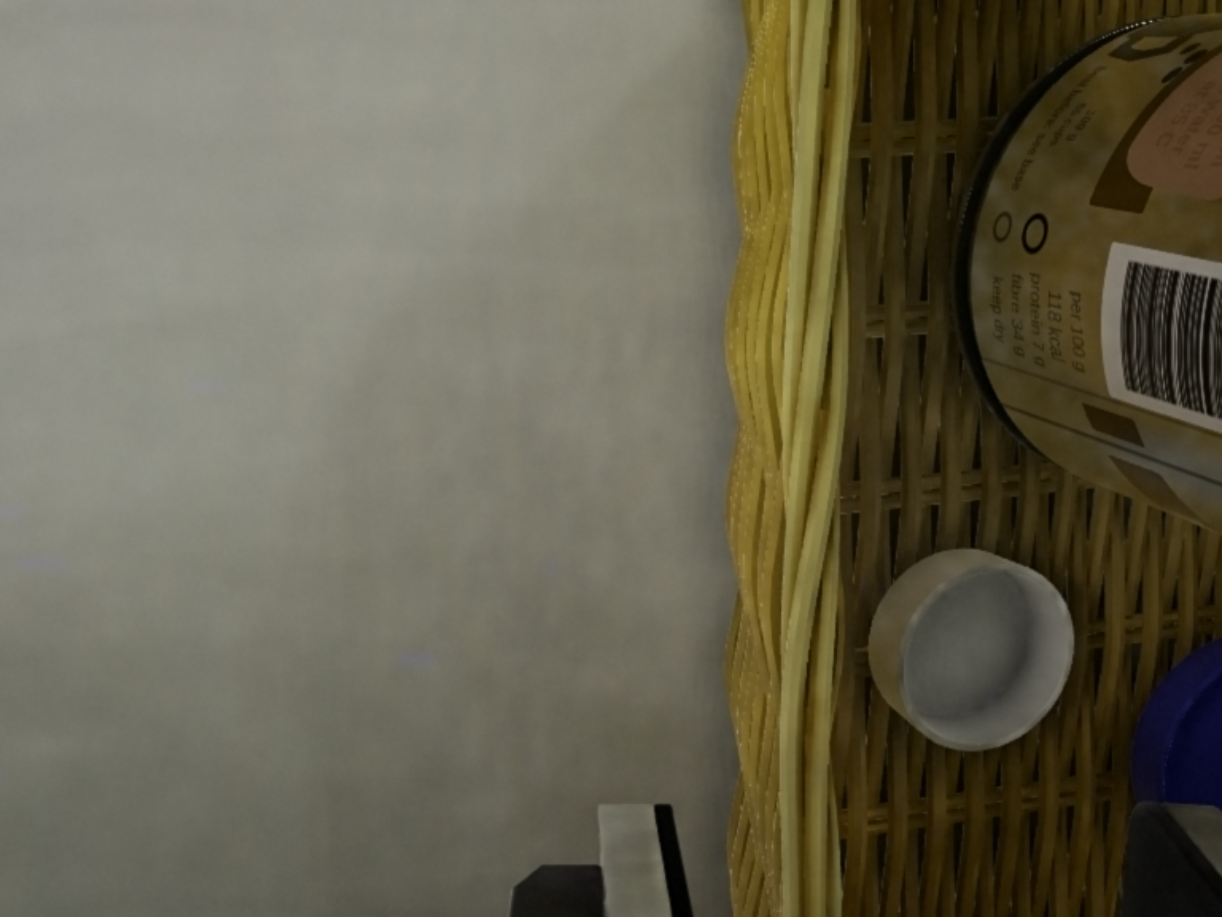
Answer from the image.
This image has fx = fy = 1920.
- Tell me the distance between the camera and the white cap at 1000,640.
A) 18.6 cm
B) 49.2 cm
C) 30.3 cm
- C) 30.3 cm
- The white cap at 1000,640: how wide?
A) 5.7 cm
B) 3.1 cm
C) 1.7 cm
- B) 3.1 cm
